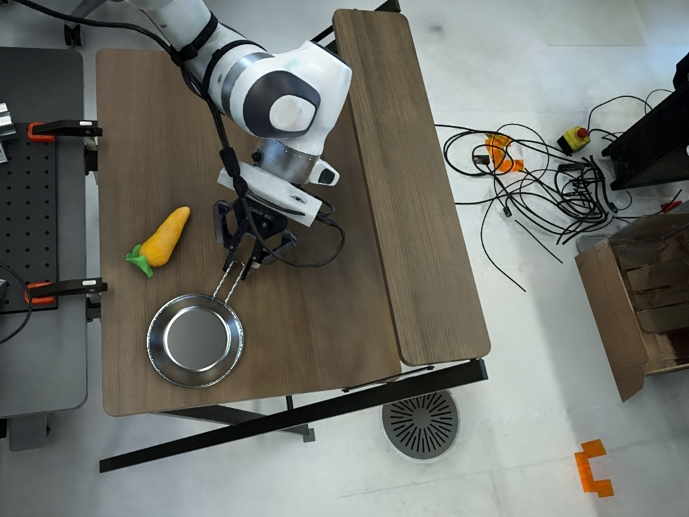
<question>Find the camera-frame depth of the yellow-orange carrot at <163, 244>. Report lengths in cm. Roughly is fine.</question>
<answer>88 centimeters</answer>
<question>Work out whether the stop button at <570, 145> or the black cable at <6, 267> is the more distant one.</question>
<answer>The stop button</answer>
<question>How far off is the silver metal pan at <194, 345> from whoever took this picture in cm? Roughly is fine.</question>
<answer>84 centimeters</answer>
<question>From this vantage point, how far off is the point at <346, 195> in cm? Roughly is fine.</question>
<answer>104 centimeters</answer>
